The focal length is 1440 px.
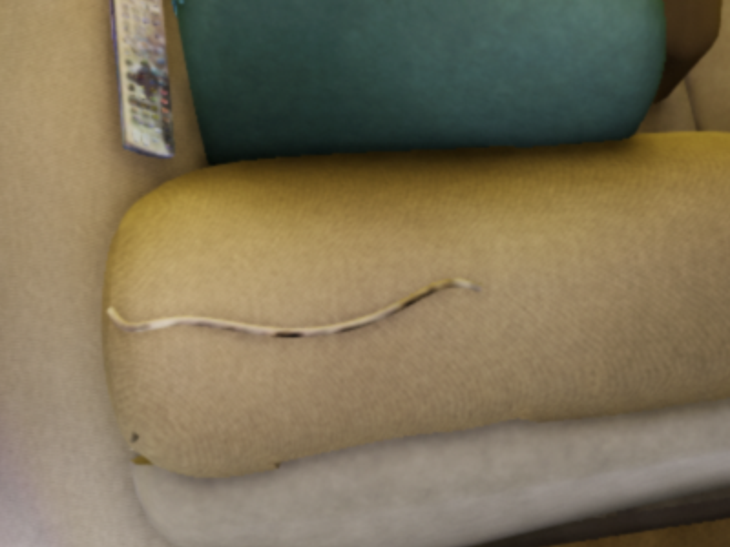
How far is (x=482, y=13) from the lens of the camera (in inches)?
45.31

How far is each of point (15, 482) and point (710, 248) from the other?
1.944 feet

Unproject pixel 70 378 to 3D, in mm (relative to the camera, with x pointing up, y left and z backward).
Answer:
(-86, 243, -1193)

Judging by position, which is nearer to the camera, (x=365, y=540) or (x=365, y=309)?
(x=365, y=309)

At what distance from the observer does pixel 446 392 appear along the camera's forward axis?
111.7 centimetres

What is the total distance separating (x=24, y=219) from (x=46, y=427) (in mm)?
178

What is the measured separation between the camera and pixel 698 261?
1.117 meters

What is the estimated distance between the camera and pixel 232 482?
44.14 inches

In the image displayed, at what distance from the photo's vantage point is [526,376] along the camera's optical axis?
1.125 m

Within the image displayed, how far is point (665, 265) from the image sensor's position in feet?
3.663

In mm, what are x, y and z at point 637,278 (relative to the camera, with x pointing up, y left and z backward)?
(-4, -213, -1116)

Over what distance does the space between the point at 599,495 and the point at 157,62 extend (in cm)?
55.8

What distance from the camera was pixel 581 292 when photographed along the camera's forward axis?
111.6 cm

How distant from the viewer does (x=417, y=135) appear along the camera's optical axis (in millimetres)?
1286

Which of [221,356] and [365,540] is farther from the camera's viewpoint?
[365,540]

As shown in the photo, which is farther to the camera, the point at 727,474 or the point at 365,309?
the point at 727,474

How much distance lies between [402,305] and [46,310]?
31.2 cm

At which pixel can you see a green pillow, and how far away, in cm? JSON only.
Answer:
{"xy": [289, 26], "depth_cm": 120.3}
